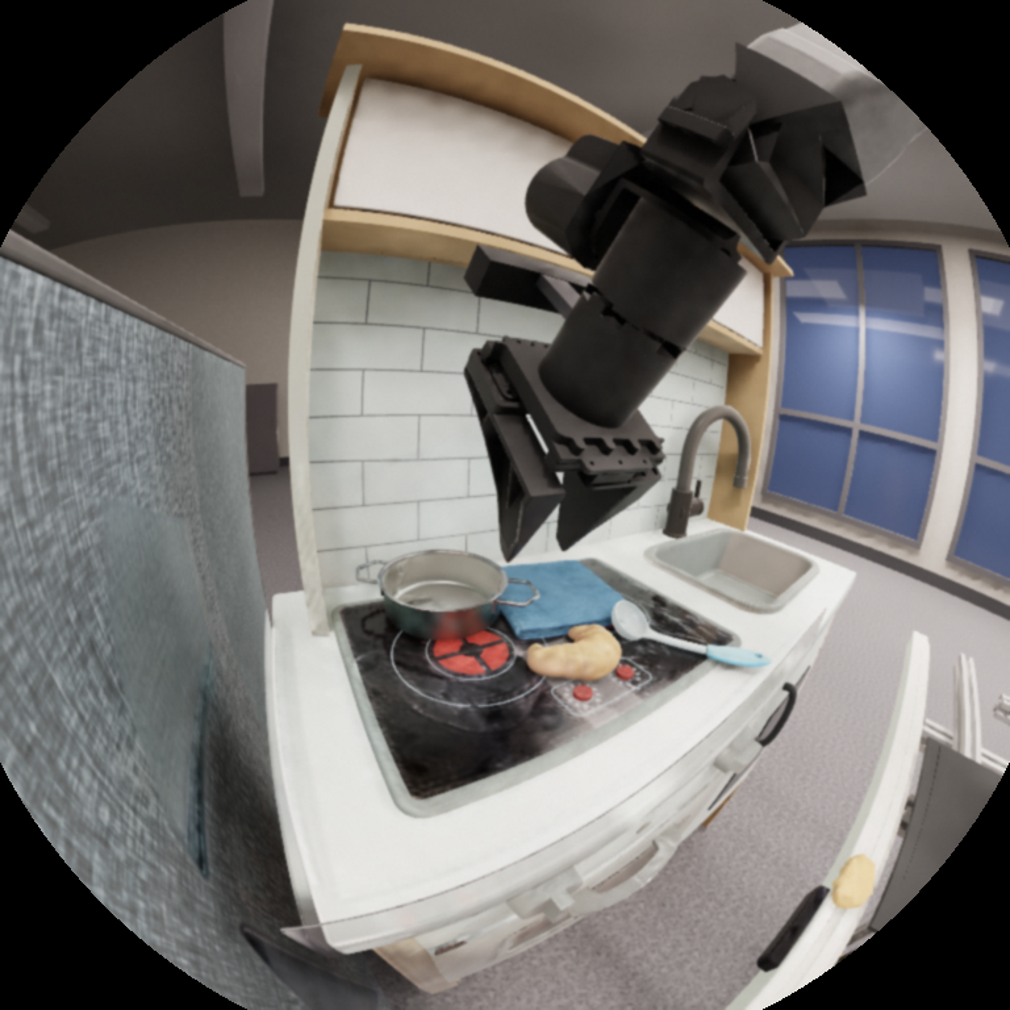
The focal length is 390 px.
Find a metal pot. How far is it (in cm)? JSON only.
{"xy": [414, 601], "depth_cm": 30.3}
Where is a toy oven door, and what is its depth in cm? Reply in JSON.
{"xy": [592, 894], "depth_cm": 17.8}
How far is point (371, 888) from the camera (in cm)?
9.1
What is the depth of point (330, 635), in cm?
25.2
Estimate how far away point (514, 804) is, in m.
0.141
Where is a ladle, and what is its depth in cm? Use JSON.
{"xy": [634, 624], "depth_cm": 28.5}
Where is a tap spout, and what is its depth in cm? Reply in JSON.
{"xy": [684, 470], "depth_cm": 48.6}
